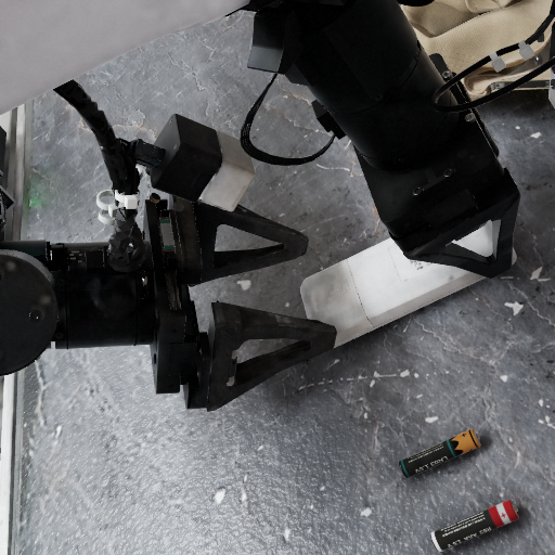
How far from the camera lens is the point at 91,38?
1.154 ft

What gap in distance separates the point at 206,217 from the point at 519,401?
0.210 m

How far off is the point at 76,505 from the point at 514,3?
441mm

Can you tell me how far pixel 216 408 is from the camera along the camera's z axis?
21.38 inches

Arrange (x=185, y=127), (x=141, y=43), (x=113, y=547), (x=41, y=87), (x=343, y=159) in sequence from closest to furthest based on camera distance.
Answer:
(x=41, y=87) < (x=141, y=43) < (x=185, y=127) < (x=113, y=547) < (x=343, y=159)

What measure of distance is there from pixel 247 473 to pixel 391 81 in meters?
0.248

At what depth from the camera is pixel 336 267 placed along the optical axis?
60.7 cm

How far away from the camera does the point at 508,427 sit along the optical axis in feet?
1.657

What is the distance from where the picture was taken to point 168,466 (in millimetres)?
603

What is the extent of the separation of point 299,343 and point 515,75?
0.743ft

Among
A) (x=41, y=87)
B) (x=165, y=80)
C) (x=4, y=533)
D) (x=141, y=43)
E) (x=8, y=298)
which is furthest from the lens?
(x=165, y=80)

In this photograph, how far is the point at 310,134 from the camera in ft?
2.418

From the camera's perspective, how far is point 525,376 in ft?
1.702

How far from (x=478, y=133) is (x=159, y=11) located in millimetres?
194

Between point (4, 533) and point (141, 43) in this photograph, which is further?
point (4, 533)

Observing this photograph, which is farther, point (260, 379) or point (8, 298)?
point (260, 379)

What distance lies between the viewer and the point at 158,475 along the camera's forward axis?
1.975 feet

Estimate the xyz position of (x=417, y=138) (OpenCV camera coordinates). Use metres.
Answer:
(0.071, -0.070, 0.484)

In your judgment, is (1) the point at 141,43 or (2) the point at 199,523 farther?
(2) the point at 199,523

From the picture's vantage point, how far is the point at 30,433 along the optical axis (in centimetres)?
68.6

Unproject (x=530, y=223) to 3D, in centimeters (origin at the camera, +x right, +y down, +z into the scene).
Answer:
(15.2, -3.2, 58.0)

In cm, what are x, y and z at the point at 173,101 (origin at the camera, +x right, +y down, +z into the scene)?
(-9.3, -15.8, 86.4)

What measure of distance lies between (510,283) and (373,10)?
199 millimetres
